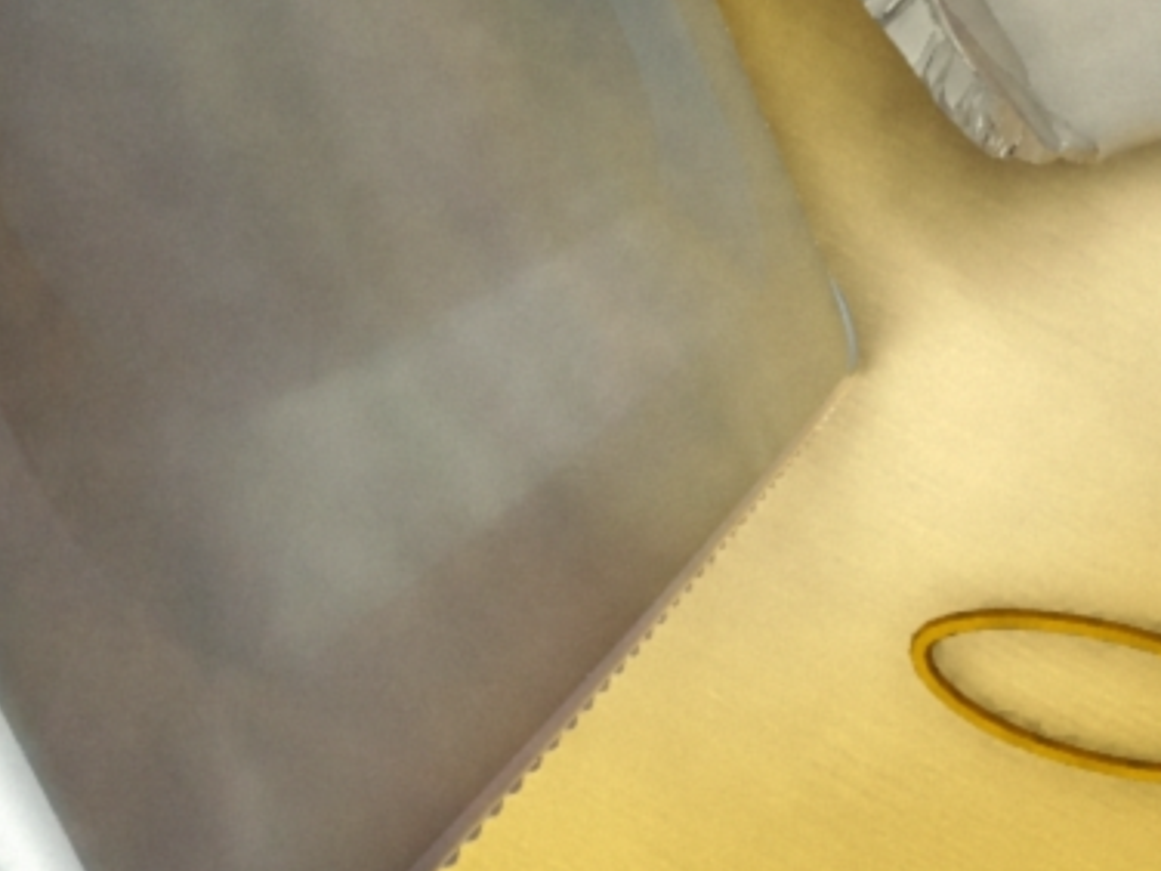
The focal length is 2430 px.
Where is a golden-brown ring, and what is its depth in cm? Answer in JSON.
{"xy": [958, 699], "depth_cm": 41.8}
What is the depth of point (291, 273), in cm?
23.1
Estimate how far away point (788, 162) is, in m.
0.400
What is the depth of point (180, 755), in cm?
17.4
